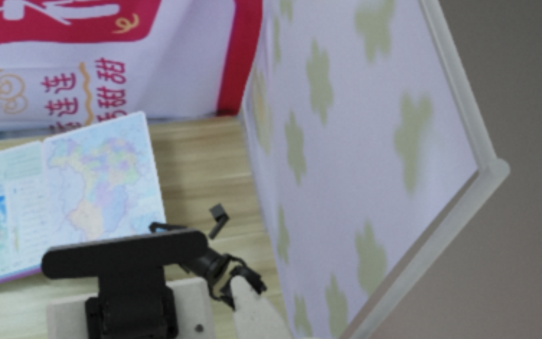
Tell me how far into the scene the spot at pixel (141, 0) sits, measured from the camera. Answer in m. Number only. Answer: 1.49
Could you estimate how far the spot at pixel (338, 227) is from the camera? Answer in m. Number only. Answer: 1.33
I'm trying to figure out if the spot at pixel (28, 160) or the spot at pixel (353, 199) is closer to the camera. Which? Answer: spot at pixel (353, 199)
Camera distance of the spot at pixel (278, 241)? Answer in m. Number only. Answer: 1.76
As seen in the photo, which lies farther from the camera: the spot at pixel (273, 52) or the spot at pixel (209, 315)? Answer: spot at pixel (273, 52)
